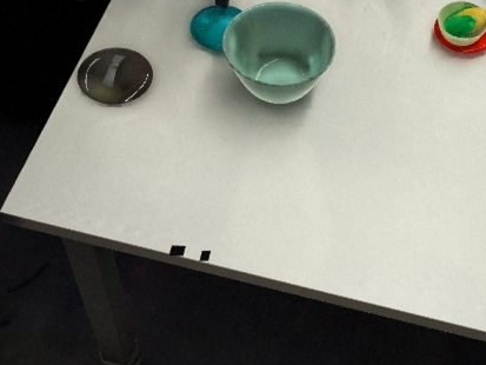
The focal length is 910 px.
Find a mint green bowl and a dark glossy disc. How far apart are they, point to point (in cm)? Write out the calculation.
Mint green bowl: at (265, 52), depth: about 142.3 cm
Dark glossy disc: at (134, 74), depth: about 138.8 cm
Difference in the image plane: about 20.2 cm
Depth difference = 142.3 - 138.8 = 3.5 cm
Straight-line distance = sqrt(difference in the image plane^2 + depth difference^2) = sqrt(20.2^2 + 3.5^2) = 20.5 cm
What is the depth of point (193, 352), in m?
2.02
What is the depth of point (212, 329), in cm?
205.0
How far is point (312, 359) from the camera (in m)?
2.03
